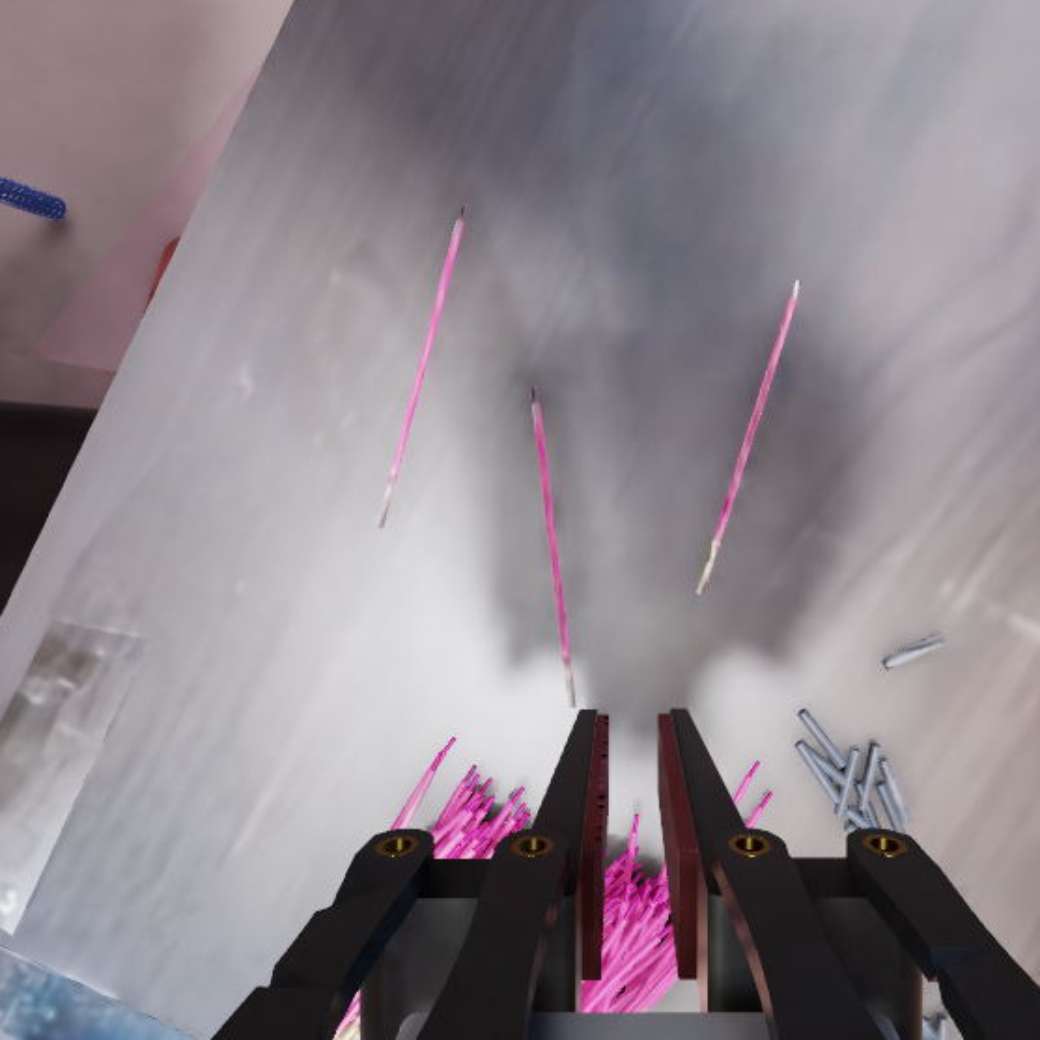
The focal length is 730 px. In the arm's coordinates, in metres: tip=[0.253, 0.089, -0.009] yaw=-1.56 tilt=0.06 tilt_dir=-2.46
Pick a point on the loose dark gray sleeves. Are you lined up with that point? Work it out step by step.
Loose dark gray sleeves: at (900, 816)
Spot straight below the gripper: (628, 711)
Offset right in the picture ≈ 0.081 m
Offset up in the picture ≈ -0.031 m
Picture right, in the arm's axes = (cos(yaw), sin(yaw)) = (cos(-1.56), sin(-1.56)) = (0.011, -1.000)
Picture up, in the arm's axes = (-sin(yaw), cos(yaw)) = (1.000, 0.011)
Move = offset right · picture right + offset up · picture up = 0.081 · (0.011, -1.000) + (-0.031) · (1.000, 0.011) = (-0.030, -0.081) m
Goal = tip + move = (0.253, 0.089) + (-0.030, -0.081) = (0.223, 0.008) m
Distance to move = √((-0.030)² + (-0.081)²) = 0.086 m
Lined up (within 0.02 m)? 0.086 ≥ 0.02, so no
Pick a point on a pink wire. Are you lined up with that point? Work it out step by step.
Pink wire: at (572, 693)
Spot straight below the gripper: (628, 711)
Offset right in the picture ≈ -0.016 m
Offset up in the picture ≈ 0.007 m
Picture right, in the arm's axes = (cos(yaw), sin(yaw)) = (cos(-1.56), sin(-1.56)) = (0.011, -1.000)
Picture up, in the arm's axes = (-sin(yaw), cos(yaw)) = (1.000, 0.011)
Move = offset right · picture right + offset up · picture up = -0.016 · (0.011, -1.000) + 0.007 · (1.000, 0.011) = (0.007, 0.016) m
Goal = tip + move = (0.253, 0.089) + (0.007, 0.016) = (0.260, 0.105) m
Distance to move = √(0.007² + 0.016²) = 0.017 m
Lined up (within 0.02 m)? 0.017 < 0.02, so yes
